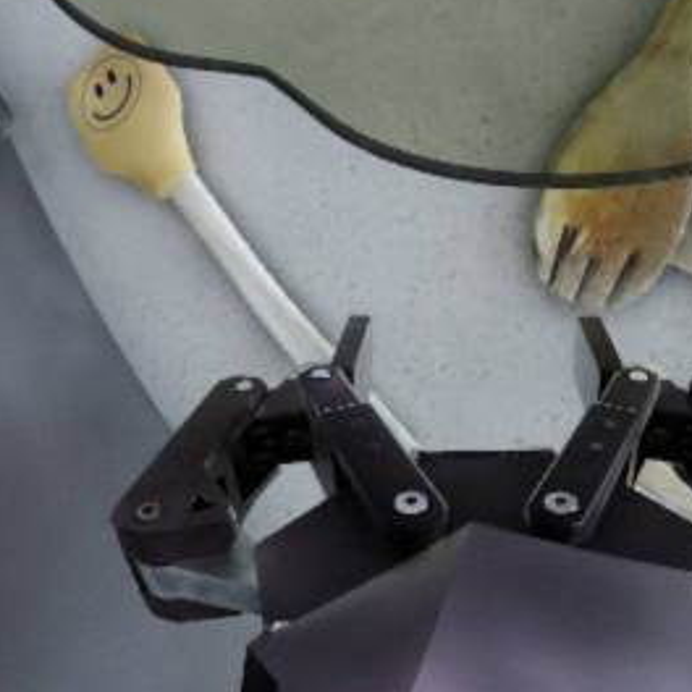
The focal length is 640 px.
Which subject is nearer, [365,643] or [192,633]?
[365,643]

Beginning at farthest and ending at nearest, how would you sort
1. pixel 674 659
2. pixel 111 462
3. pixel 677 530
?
1. pixel 111 462
2. pixel 677 530
3. pixel 674 659

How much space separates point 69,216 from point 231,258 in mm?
88

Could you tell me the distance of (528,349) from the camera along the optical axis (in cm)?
25.9

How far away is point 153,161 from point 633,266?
20.0 centimetres

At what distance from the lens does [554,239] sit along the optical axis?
0.24 m

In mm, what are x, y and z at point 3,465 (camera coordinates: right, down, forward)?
(-117, 43, 197)

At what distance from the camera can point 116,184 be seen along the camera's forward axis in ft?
0.89

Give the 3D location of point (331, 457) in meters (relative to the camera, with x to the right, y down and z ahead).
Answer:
(-0.003, 0.024, 0.136)

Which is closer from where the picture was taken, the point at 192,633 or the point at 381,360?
the point at 192,633

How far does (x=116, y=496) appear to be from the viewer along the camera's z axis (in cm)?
24.1

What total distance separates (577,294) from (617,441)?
14.4cm

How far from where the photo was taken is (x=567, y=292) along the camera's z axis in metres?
0.24

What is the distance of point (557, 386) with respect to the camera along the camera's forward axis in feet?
0.86

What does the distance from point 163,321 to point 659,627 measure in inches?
9.93

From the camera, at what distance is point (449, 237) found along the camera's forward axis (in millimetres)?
251

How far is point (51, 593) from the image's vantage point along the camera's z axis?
0.19 metres
